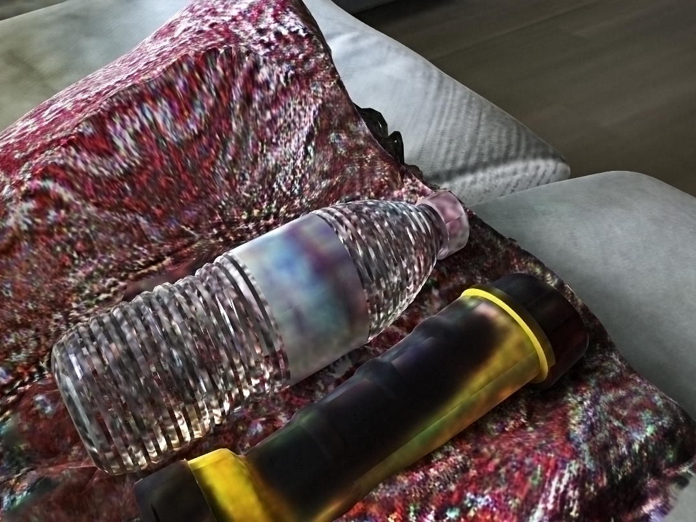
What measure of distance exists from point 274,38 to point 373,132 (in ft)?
0.257

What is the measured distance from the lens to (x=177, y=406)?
248 millimetres

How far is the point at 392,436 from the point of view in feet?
0.769

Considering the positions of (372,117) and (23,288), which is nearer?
(23,288)

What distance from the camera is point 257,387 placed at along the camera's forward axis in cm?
26.8

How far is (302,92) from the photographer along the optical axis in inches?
13.97

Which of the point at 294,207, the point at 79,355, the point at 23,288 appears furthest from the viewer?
the point at 294,207

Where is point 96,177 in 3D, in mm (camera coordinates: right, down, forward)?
(-127, -42, 327)

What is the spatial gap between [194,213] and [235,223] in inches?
0.90

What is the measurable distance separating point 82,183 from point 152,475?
0.165 meters

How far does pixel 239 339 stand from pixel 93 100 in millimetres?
166

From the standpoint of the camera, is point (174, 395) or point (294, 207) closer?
point (174, 395)

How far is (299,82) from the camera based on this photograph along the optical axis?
0.354 metres

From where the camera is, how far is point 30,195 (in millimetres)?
315

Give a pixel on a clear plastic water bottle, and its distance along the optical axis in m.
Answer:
[253,290], 0.260 m

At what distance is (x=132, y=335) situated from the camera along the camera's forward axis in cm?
24.6

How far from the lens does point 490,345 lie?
253mm

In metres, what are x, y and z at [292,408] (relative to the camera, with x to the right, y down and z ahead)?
(-0.024, 0.063, 0.279)
